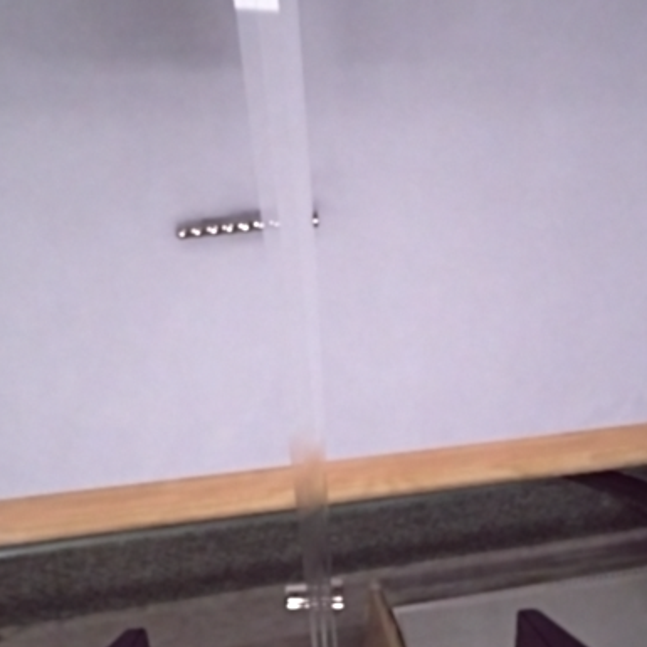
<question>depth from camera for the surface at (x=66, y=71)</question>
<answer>29.2 cm.</answer>
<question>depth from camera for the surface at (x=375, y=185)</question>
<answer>35.2 cm.</answer>
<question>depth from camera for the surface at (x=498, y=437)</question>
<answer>46.8 cm.</answer>
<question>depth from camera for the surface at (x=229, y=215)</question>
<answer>34.2 cm.</answer>
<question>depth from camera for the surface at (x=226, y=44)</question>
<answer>30.2 cm.</answer>
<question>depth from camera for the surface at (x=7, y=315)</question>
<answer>34.1 cm.</answer>
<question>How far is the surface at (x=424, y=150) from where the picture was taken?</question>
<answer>34.8 cm.</answer>
